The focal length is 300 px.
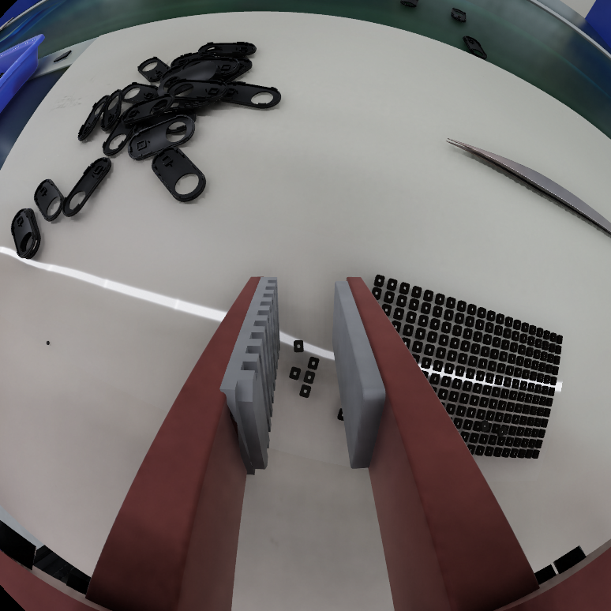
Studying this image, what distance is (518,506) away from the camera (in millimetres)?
80

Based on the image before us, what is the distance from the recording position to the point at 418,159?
105mm

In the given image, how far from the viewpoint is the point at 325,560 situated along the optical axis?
79mm

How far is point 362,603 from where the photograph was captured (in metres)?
0.074

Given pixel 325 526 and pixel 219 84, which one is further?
pixel 219 84

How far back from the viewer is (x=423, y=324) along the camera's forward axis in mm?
91

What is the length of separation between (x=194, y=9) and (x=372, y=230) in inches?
9.63

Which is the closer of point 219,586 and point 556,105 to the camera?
point 219,586

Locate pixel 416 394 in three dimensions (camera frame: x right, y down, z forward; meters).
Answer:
(0.014, 0.011, 0.034)

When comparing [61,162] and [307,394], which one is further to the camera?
[61,162]

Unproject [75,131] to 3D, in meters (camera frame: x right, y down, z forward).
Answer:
(-0.132, -0.096, 0.110)

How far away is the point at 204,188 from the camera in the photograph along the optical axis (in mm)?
102

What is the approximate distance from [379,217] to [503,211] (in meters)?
0.058

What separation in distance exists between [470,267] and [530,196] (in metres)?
0.059

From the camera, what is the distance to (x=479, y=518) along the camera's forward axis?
0.059 feet

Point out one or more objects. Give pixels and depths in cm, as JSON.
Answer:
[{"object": "steel tweezers", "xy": [564, 195], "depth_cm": 9.8}, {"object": "black shell", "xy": [154, 141], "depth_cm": 10.3}]

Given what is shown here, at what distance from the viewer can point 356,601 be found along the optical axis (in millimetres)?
74

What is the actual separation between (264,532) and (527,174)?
0.183 meters
